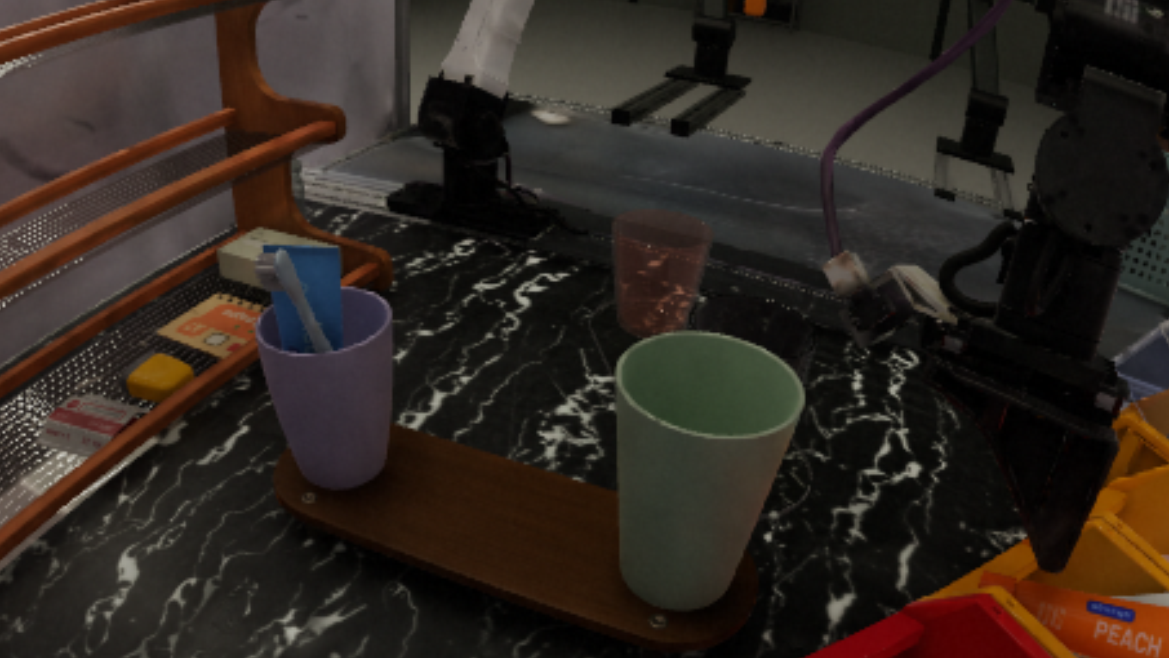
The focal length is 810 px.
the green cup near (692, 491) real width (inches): 3.0
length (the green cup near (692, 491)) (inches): 5.5
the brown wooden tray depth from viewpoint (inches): 19.0
